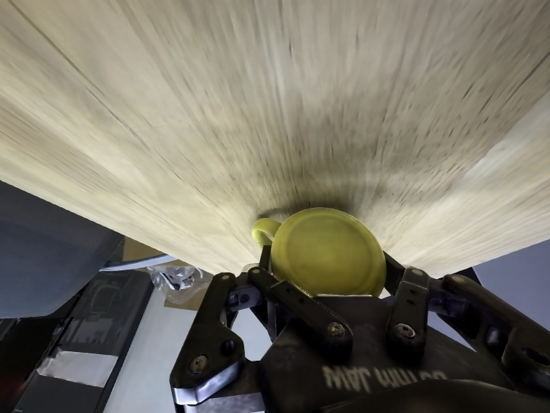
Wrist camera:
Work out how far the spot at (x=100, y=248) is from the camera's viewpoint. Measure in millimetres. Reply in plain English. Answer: The depth is 568 mm.
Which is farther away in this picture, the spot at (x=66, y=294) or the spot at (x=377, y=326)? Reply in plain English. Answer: My answer is the spot at (x=66, y=294).
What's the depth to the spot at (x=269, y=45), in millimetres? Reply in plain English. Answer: Roughly 66 mm from the viewpoint.
